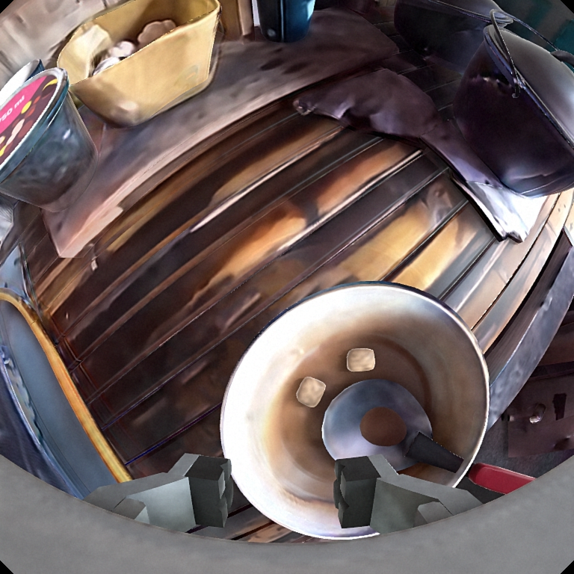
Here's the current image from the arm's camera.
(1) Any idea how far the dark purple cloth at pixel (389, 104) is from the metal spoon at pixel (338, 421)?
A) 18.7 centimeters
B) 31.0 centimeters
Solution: B
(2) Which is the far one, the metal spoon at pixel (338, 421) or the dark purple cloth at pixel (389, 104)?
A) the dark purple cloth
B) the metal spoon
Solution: A
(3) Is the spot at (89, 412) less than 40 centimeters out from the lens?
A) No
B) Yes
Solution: B
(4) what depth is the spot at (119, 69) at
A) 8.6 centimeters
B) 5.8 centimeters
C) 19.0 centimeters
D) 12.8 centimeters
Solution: D
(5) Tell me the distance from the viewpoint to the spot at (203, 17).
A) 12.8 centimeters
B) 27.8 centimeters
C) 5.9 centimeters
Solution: A
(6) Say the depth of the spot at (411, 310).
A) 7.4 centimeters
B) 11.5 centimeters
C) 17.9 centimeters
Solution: C
